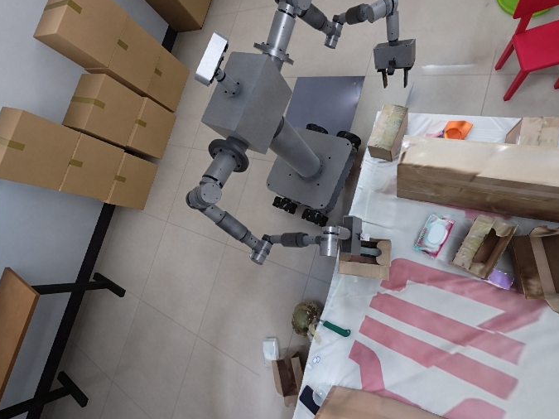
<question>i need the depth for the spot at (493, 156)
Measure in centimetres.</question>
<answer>65.9cm</answer>
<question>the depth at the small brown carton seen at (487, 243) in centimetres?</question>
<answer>95.3cm</answer>
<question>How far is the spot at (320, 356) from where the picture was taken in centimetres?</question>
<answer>117.1cm</answer>
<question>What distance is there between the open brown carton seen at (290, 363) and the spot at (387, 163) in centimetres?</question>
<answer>136.2cm</answer>
